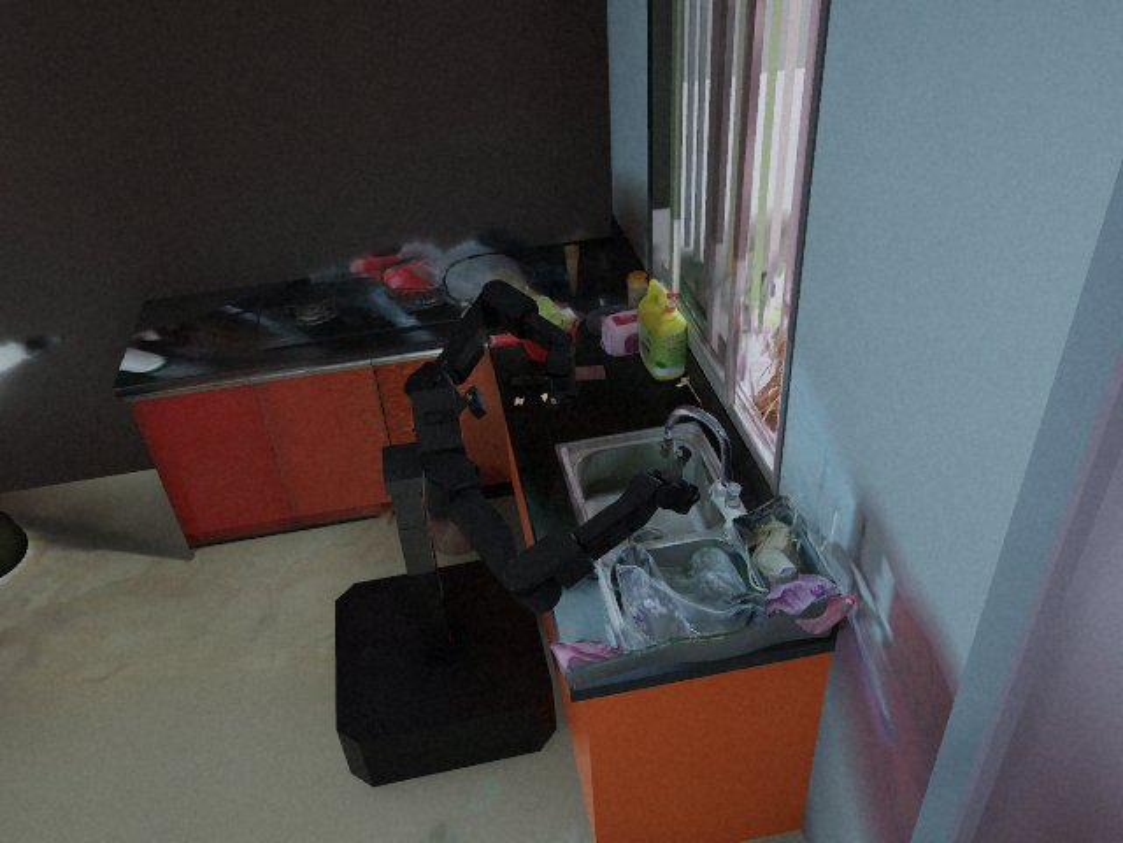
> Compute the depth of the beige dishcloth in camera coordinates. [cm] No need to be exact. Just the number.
204
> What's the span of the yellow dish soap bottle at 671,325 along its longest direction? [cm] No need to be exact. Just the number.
29
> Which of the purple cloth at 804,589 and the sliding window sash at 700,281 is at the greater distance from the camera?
sliding window sash
